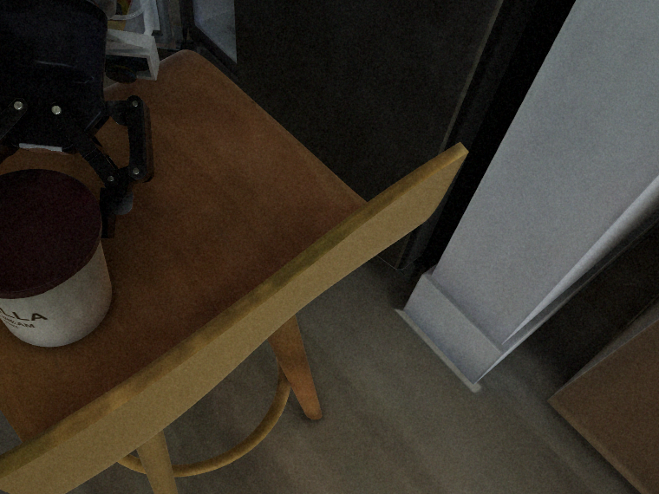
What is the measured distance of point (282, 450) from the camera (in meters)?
0.94

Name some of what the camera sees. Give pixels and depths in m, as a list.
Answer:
- wooden chair [242, 224]: 0.486 m
- ice cream tub [79, 318]: 0.380 m

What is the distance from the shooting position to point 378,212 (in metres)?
0.35

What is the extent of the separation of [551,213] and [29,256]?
0.64 m

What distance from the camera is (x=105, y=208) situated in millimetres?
386

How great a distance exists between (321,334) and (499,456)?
1.330 ft

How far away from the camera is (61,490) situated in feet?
0.95

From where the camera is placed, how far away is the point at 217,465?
28.78 inches

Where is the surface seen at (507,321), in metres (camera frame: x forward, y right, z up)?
(0.917, 0.302, -0.127)

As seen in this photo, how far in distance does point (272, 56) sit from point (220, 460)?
70.5 cm

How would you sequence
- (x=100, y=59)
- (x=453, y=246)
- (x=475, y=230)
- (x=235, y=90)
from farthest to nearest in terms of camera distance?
(x=453, y=246), (x=475, y=230), (x=235, y=90), (x=100, y=59)

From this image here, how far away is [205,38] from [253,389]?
936 mm

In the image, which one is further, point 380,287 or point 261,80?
point 380,287

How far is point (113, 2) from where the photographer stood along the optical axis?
39.1cm

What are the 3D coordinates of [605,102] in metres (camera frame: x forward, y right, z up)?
(0.615, 0.303, 0.158)

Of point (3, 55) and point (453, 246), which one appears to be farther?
point (453, 246)

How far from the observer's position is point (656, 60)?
1.823 feet

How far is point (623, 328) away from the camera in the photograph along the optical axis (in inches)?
46.61
